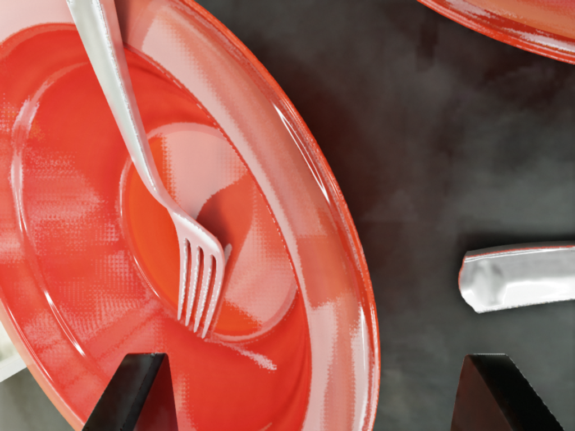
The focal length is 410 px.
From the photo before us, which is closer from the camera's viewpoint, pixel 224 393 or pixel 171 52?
pixel 171 52

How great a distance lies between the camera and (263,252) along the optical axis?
151 millimetres

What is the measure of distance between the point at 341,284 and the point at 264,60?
3.25 inches

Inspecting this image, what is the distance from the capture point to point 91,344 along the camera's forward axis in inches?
6.94

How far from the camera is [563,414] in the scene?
0.115 meters

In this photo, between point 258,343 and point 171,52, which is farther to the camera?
point 258,343

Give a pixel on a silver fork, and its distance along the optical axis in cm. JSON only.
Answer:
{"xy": [106, 51], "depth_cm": 8.7}

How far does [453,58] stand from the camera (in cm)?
10.3

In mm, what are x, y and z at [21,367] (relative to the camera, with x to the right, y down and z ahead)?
(-174, 100, 266)

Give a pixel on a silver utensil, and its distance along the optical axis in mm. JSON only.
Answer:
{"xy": [522, 280], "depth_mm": 105}

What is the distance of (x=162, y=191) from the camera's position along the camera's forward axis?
4.85 inches

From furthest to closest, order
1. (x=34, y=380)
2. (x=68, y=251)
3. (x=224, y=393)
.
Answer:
(x=34, y=380), (x=68, y=251), (x=224, y=393)

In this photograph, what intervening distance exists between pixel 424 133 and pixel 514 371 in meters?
0.066

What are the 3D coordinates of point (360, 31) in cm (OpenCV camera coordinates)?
(2.0, -5.1, 11.2)

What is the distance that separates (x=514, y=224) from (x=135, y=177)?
0.474 feet

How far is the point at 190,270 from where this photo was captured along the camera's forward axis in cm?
17.5

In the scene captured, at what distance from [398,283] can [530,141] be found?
55 millimetres

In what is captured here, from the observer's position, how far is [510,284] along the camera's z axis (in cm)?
10.6

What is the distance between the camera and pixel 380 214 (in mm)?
125
